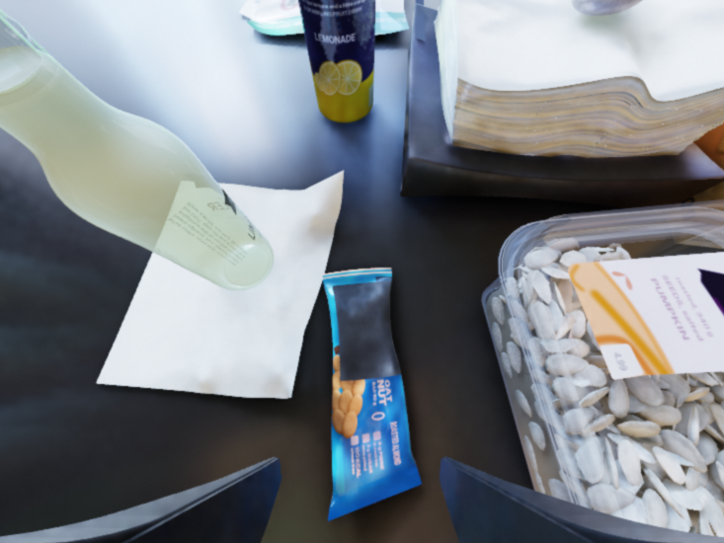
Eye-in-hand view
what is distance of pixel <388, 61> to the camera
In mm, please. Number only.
272
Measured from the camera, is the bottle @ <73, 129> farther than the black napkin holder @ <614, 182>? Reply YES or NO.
NO
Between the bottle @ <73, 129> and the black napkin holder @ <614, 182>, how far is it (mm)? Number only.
281
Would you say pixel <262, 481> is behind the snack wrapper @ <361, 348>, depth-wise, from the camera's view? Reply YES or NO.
NO
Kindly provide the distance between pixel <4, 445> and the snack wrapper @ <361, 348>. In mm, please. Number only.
230
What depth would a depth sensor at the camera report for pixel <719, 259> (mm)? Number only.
107
